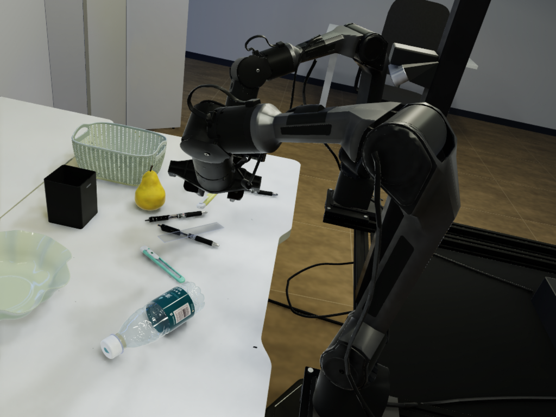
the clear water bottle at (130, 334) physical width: 0.058 metres
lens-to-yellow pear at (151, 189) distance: 1.014 metres
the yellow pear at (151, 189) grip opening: 0.066 metres
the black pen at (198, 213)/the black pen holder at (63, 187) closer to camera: the black pen holder
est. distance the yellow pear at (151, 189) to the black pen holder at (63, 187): 0.186 metres
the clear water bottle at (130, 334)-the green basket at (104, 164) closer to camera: the clear water bottle
